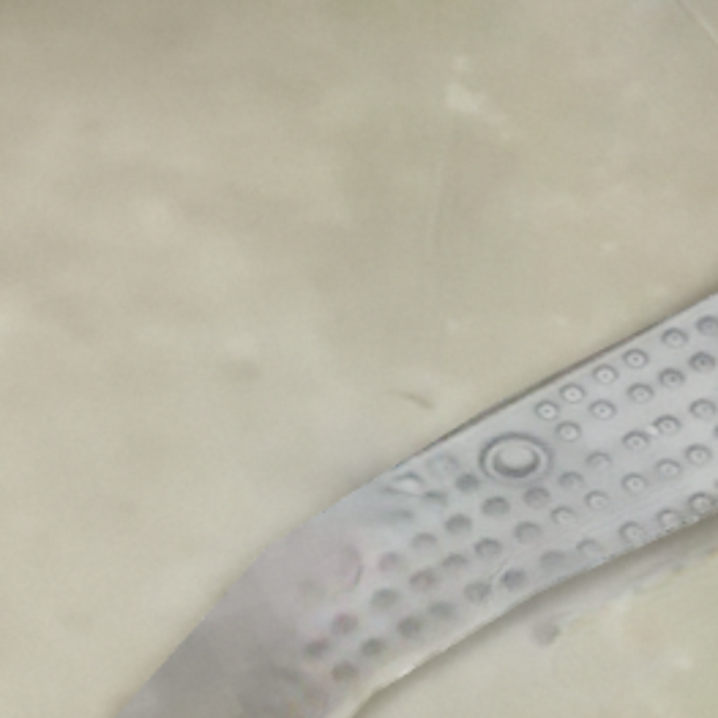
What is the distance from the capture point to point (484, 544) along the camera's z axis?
2.24 m

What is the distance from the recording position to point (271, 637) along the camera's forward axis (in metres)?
2.21

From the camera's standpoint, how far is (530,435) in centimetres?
228.2

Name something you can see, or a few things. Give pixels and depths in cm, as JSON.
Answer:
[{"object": "footboard plate", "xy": [361, 577], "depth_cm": 222.6}]

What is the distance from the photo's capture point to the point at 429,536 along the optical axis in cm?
224.1

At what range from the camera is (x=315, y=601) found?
2.22 meters

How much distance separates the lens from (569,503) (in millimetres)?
2253

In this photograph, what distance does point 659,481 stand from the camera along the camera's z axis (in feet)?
7.42

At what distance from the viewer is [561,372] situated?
2308 millimetres
